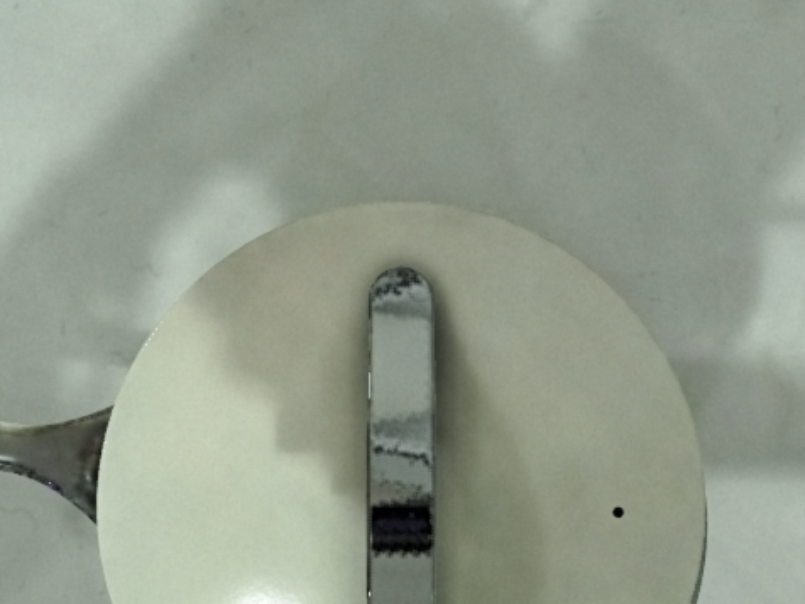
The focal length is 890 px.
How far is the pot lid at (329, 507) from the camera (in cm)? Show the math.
Real size ≈ 21.0 cm
Edge pixels: (96, 507), (705, 507)
Size in the image = 705 − 96 = 609 px
Depth = focal length × real size / size in the image = 890 × 21.0 / 609 = 30.7 cm
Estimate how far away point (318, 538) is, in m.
0.306
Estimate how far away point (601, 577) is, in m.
0.307
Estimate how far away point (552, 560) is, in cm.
30.6
